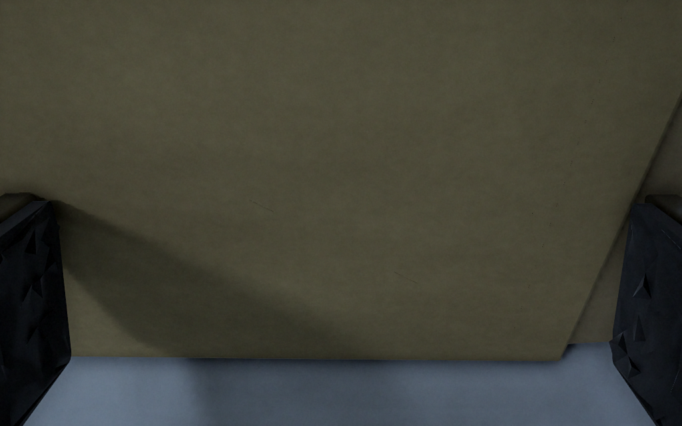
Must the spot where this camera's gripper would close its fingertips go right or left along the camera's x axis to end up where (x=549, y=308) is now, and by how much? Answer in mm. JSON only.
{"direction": "right", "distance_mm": 31}

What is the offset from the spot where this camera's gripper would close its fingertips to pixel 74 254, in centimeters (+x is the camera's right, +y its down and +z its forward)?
(-3.6, -0.3, 0.6)

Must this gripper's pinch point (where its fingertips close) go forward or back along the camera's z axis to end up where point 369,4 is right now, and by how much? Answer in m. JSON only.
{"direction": "back", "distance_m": 0.024}

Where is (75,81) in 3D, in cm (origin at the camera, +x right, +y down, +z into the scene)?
(-2.8, -1.4, 7.6)

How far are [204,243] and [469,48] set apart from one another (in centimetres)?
4.4

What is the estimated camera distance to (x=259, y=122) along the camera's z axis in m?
0.080

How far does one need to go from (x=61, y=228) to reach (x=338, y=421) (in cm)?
5.1

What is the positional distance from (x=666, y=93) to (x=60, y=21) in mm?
63

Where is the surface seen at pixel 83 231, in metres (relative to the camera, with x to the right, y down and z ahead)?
(-0.034, 0.002, 0.094)

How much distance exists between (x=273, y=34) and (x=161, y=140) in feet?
0.065

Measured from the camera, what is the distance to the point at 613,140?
0.268 ft

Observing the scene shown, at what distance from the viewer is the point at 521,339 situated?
0.113 m

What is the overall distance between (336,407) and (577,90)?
0.064 metres

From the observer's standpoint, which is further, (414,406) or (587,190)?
(414,406)

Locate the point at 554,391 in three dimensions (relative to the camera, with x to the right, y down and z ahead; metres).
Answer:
(0.035, 0.029, 0.117)

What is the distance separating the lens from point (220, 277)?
10.2 centimetres

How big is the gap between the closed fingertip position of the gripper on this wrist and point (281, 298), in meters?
0.016

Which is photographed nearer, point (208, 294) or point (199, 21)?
point (199, 21)

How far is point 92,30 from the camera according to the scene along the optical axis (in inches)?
2.80

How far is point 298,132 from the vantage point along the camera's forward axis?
3.19 inches

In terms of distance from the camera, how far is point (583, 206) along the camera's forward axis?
0.295 ft

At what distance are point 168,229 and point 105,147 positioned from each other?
0.015m

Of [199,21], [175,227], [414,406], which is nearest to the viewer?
[199,21]

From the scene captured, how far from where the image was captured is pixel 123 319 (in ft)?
0.362

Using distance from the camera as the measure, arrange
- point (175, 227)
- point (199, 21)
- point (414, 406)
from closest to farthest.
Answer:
point (199, 21) < point (175, 227) < point (414, 406)

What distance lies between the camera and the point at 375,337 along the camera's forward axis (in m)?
0.114

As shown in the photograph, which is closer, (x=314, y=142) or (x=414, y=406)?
(x=314, y=142)
